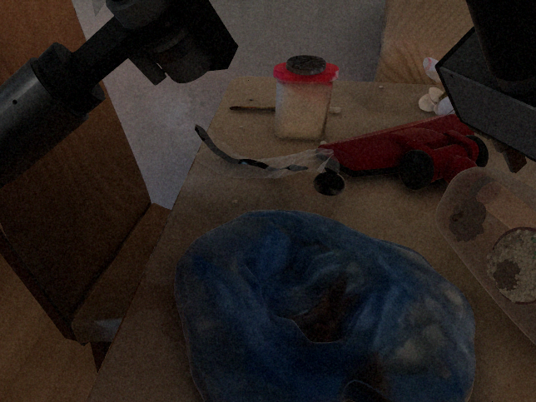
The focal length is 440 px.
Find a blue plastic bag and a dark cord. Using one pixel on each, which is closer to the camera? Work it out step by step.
Blue plastic bag: pixel (237, 324), depth ≈ 40.5 cm
Dark cord: pixel (229, 161), depth ≈ 68.3 cm
Depths: 40.5 < 68.3
Closer to the camera: blue plastic bag
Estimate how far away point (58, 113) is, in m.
0.482
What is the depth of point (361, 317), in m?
0.422
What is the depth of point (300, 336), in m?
0.400
